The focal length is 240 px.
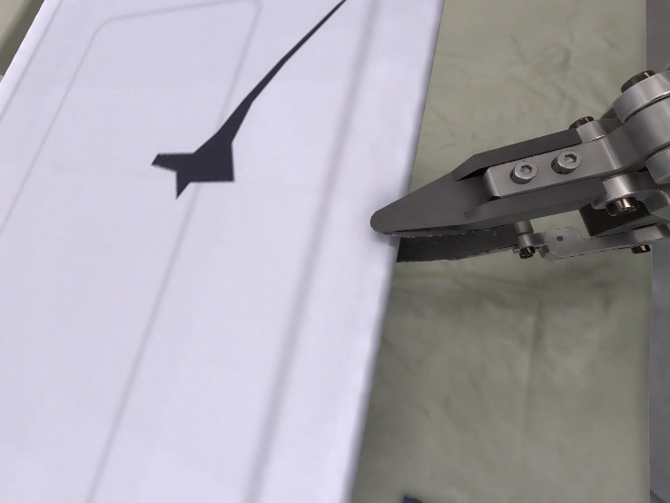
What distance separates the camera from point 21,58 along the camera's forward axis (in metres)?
0.211

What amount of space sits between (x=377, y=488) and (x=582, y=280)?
43.8 centimetres

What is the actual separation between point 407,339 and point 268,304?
360mm

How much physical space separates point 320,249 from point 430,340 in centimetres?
36.7

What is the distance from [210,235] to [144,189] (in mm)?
55

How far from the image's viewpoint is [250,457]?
0.296ft

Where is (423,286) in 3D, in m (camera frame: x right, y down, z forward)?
(0.152, 0.060, 0.416)

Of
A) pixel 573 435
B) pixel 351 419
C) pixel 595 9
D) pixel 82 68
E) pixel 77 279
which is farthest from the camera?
pixel 595 9

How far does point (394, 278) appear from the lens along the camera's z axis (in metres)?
0.432

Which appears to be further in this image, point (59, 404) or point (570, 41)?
point (570, 41)

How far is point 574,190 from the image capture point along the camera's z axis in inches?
2.43

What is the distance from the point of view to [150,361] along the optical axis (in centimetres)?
11.1

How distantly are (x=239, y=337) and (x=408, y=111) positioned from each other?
11.8cm

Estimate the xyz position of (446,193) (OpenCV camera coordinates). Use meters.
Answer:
(0.035, -0.018, 0.076)

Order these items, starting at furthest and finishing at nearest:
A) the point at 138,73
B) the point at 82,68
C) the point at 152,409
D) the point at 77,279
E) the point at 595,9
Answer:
the point at 595,9 → the point at 82,68 → the point at 138,73 → the point at 77,279 → the point at 152,409

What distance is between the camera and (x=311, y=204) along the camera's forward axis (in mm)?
105

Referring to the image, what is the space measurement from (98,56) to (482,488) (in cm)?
62.3

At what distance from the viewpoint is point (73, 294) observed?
0.435 feet

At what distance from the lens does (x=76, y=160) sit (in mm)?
158

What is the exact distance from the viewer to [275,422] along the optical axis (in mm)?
90

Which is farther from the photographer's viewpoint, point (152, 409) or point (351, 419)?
point (152, 409)

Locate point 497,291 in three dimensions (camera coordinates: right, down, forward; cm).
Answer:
(25.8, 6.4, 38.4)
